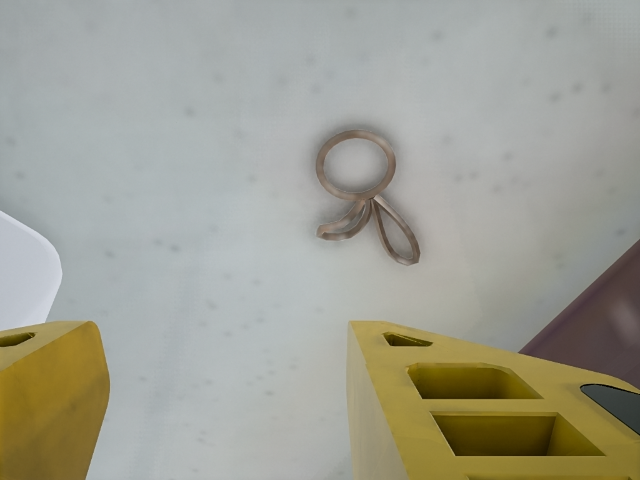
Query: How far does the spot at pixel (50, 407) sit from the spot at pixel (463, 476)?
[A] 5.4 centimetres
[B] 10.7 centimetres
Result: A
Query: Estimate how far from the lens the spot at pixel (379, 362) is.
[A] 6.3 centimetres
[B] 3.4 centimetres
Result: A
Query: Can you tell how far the spot at pixel (424, 365) is from the camera?
[A] 6.3 centimetres
[B] 3.2 centimetres
[C] 12.3 centimetres
Result: A
Query: How far into the scene is the spot at pixel (463, 476), counting from the camera?
[A] 3.9 centimetres
[B] 8.0 centimetres
Result: A
